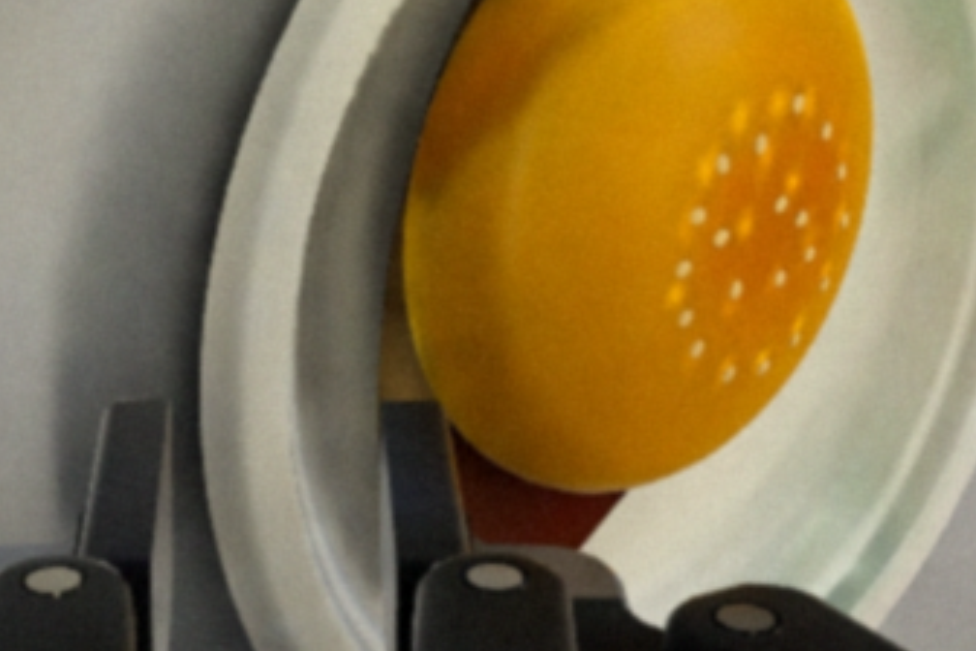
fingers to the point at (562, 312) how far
1.7 inches

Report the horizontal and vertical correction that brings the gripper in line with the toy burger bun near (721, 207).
right 2.0 inches, up 0.7 inches

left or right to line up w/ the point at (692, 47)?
right

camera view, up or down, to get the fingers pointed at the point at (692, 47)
up

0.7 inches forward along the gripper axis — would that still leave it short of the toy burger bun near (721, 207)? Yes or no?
yes

